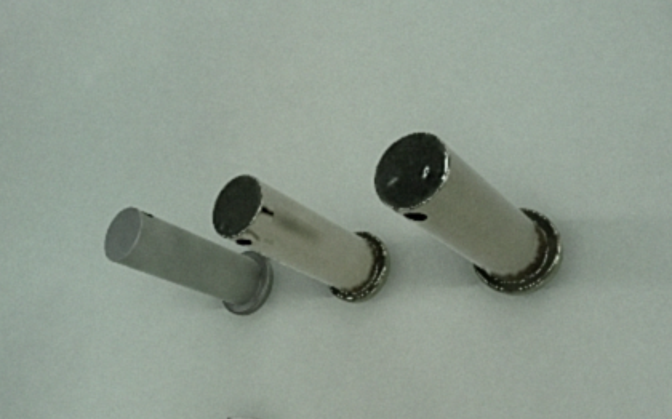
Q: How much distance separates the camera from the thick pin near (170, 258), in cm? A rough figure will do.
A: I'd say 21 centimetres.
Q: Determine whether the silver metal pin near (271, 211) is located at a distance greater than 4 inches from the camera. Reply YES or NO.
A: YES
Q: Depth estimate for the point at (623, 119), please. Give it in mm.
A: 193 millimetres.
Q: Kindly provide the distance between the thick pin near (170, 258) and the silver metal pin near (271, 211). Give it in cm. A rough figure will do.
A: Roughly 6 centimetres in a straight line.
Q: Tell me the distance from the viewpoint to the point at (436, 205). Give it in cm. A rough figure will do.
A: Looks like 15 centimetres.
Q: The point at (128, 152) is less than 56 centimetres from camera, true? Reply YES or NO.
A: YES
